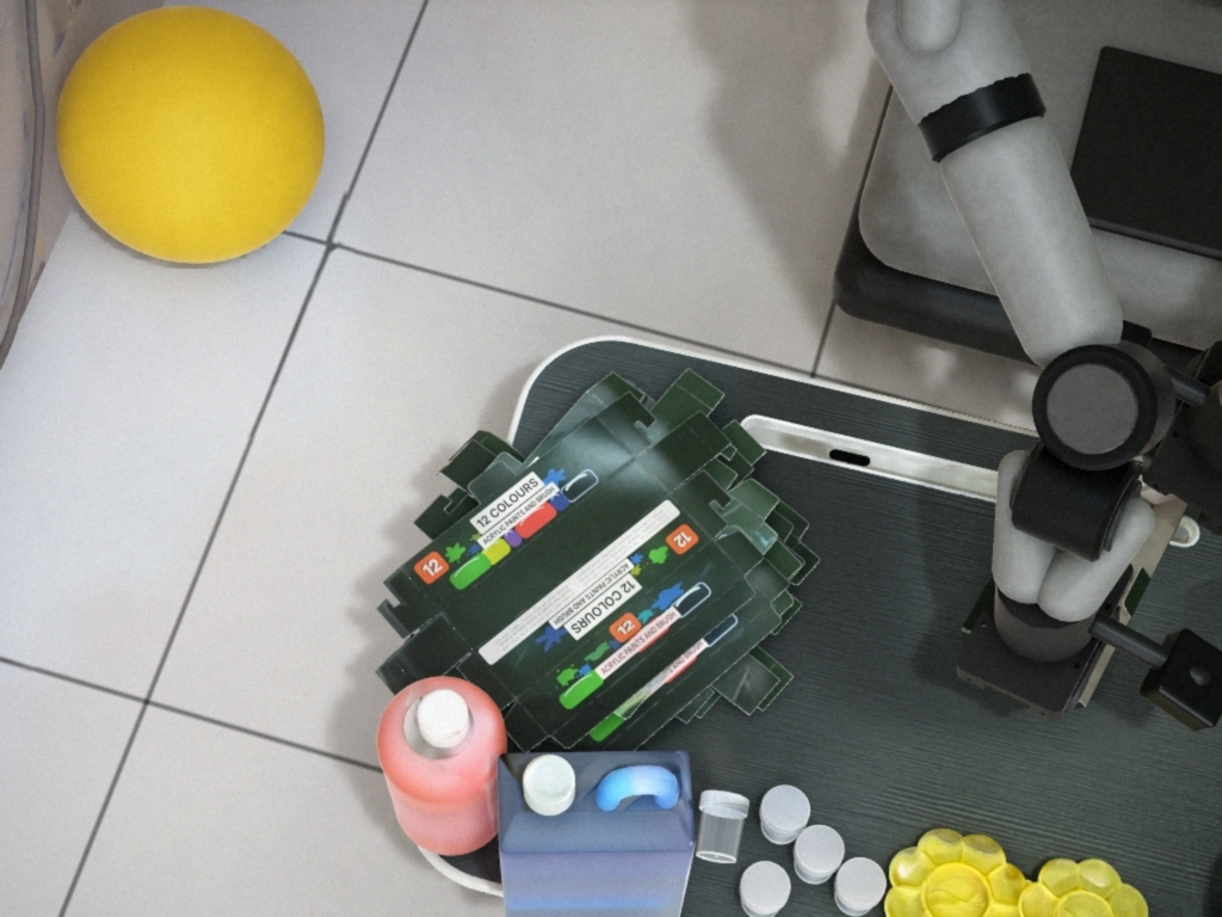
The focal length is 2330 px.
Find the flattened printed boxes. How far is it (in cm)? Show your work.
Pixel: (605, 599)
Edge pixels: (457, 667), (730, 441)
Apparent size = sqrt((730 - 457)^2 + (667 - 441)^2) = 354 px
True size: about 22.8 cm
Depth = focal length * true size / apparent size = 2330 * 22.8 / 354 = 150.1 cm
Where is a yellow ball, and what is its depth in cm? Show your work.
Pixel: (174, 111)
Edge pixels: (56, 134), (324, 134)
Apparent size = 324 - 56 = 268 px
True size: about 19.7 cm
Depth = focal length * true size / apparent size = 2330 * 19.7 / 268 = 171.3 cm
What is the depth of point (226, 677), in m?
1.704
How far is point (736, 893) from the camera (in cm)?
138.7
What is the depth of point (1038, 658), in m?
1.295
